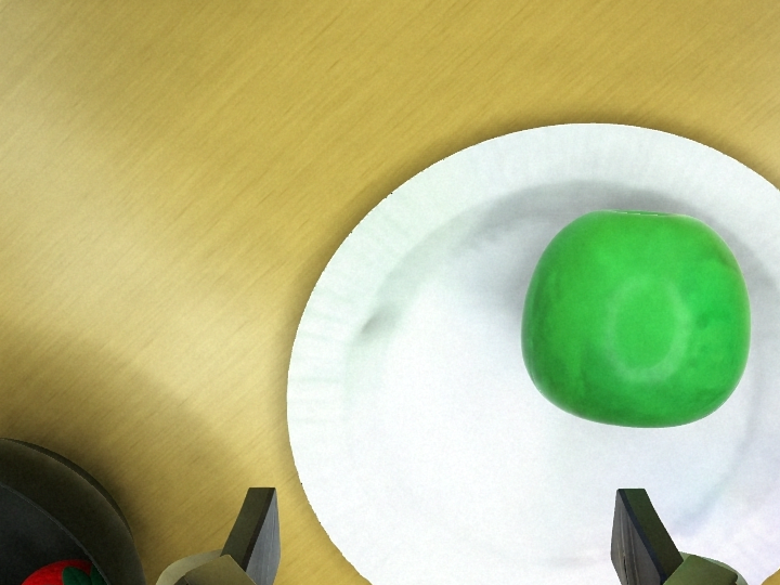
**Question:** Side offset from my fingertips to pixel <451, 31>, in centimeters?
**Answer:** 0.6 centimeters to the right

**Question:** Check whether pixel <86, 107> sits less than 9 centimeters away from the jaw tips. Answer yes or no.
**Answer:** No

**Question:** Say the move that gets the fingers lined up with pixel <557, 328>. Measure in centimeters.
**Answer:** 3.9 centimeters to the right; 3.0 centimeters up

**Question:** Along the line the hand is pointing, how far ahead of the fingertips does pixel <557, 328> lie, in centimeters?
**Answer:** 5.3 centimeters

**Question:** How far does the arm still need to advance before the fingertips are even with pixel <451, 31>, in centimeters?
**Answer:** 11.8 centimeters

